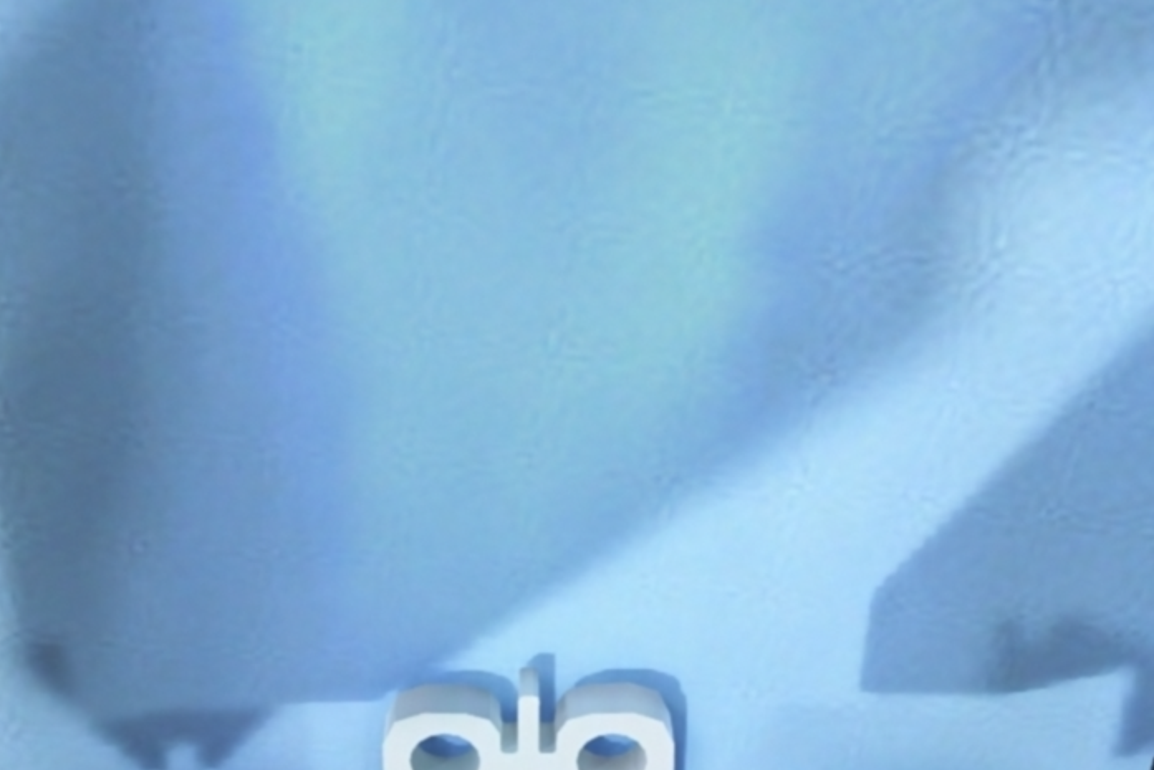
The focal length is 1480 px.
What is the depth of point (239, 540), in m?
0.086
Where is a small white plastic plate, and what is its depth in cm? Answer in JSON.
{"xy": [519, 762], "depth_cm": 9.1}
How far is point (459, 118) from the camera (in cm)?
7.6
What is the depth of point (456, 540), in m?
0.087
